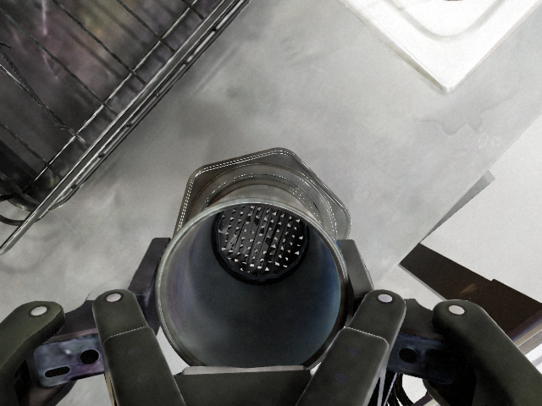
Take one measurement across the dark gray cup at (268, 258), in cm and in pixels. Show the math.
Physical size ~ 5.8 cm
Endpoints: (162, 254), (344, 261)
Apparent size = sqrt((344 - 162)**2 + (261 - 254)**2) = 182 px
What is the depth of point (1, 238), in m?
0.346
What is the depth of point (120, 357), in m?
0.101
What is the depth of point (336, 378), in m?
0.095
